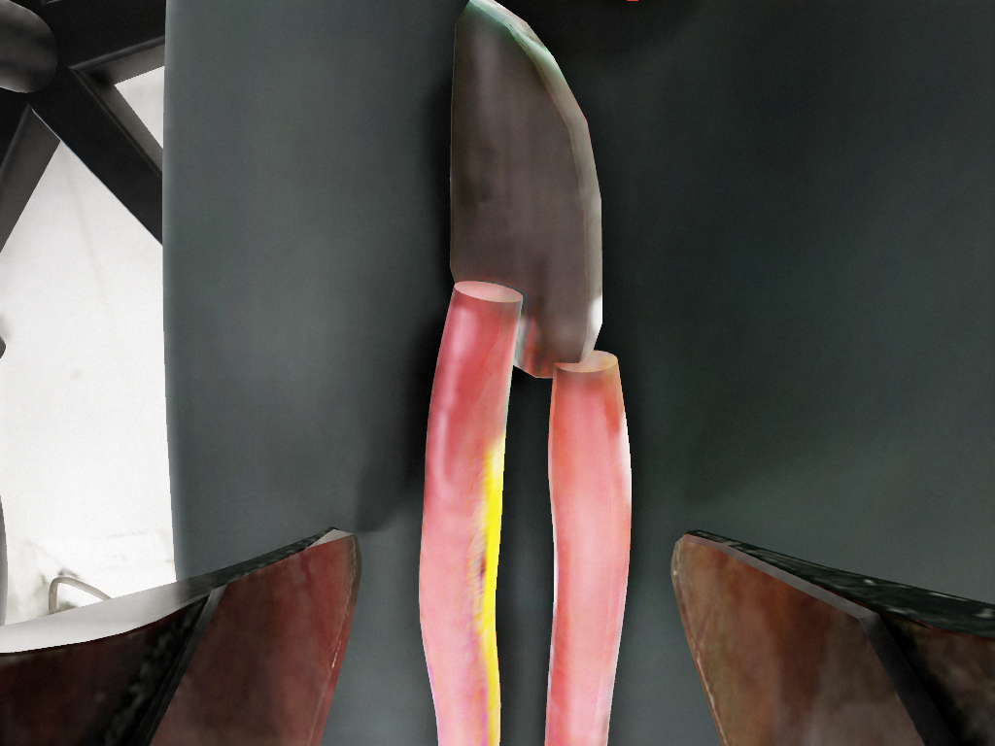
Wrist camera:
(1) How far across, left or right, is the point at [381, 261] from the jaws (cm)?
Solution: 2.5 to the left
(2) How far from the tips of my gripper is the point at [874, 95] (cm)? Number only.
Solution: 10.8
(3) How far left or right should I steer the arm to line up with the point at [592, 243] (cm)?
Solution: 1.4 to the right
